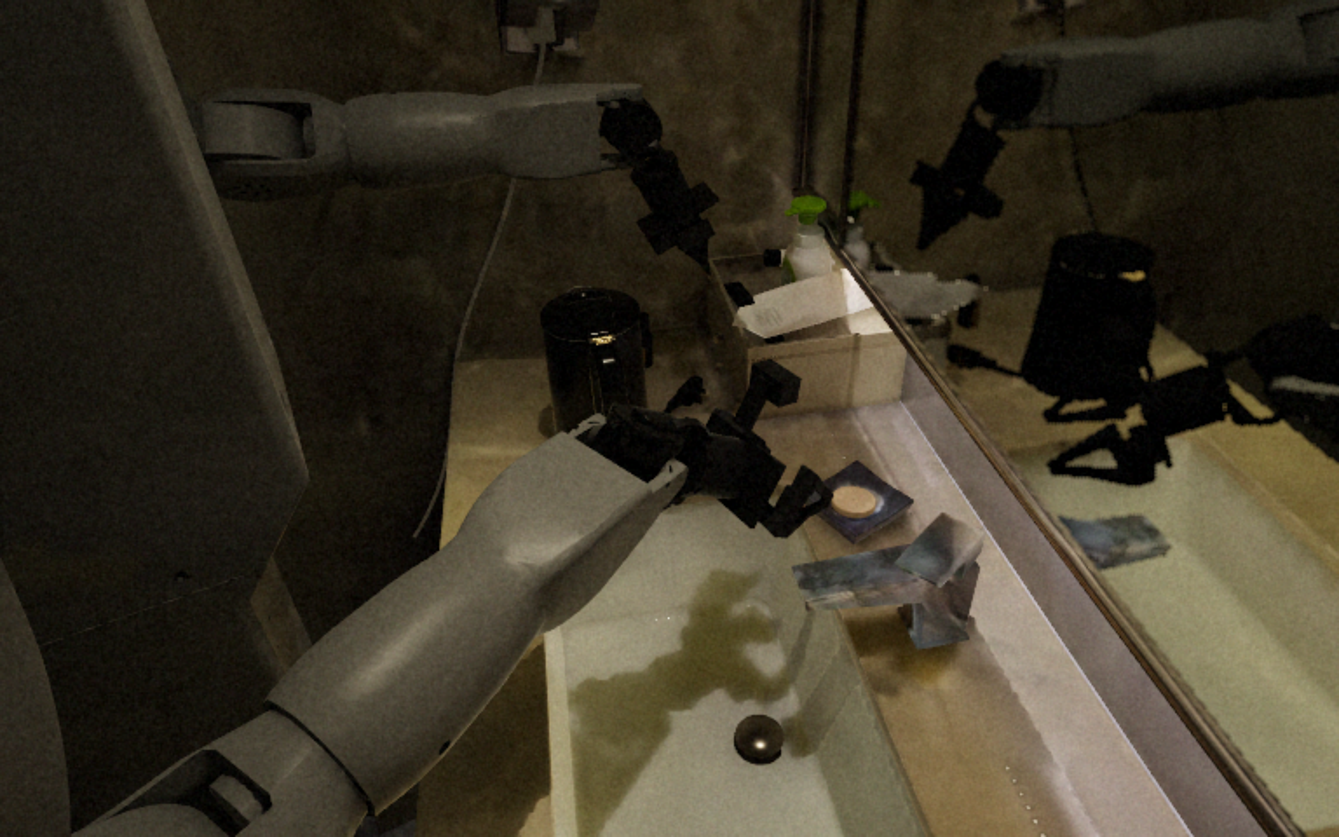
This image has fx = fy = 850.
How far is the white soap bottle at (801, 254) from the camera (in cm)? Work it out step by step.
Real span ≈ 6.7 cm
Endpoints: (795, 227), (807, 278)
Apparent span = √((807 − 795)² + (278 − 227)²) = 52 px
Depth = focal length × real span / apparent span = 850 × 6.7 / 52 = 109.5 cm
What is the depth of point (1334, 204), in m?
0.37
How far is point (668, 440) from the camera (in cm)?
67.1
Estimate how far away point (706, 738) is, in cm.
89.4
